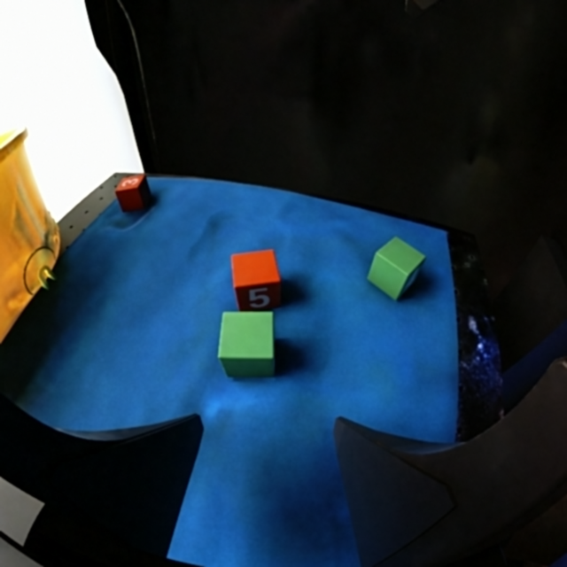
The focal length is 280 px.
Question: Tell me if the point at (350, 510) is nearer to the camera than 4 cm.
Answer: Nope.

Question: Tell me if the point at (186, 388) is nearer to the camera than 40 cm.
Answer: Yep.

Question: Tell me if the green cube at (238, 347) is nearer to the camera than 20 cm.
Answer: Yep.

Question: Tell me if the point at (74, 233) is nearer to the camera than 12 cm.
Answer: Nope.

Question: Tell me if the red cube at (256, 289) is nearer to the camera than 7.2 cm.
Answer: Nope.

Question: Tell me if the point at (501, 337) is nearer to the camera than 20 cm.
Answer: Nope.

Question: How far back from the lens is the point at (391, 284) (centimeters)?
Answer: The camera is 20.0 cm from the point at (391, 284).

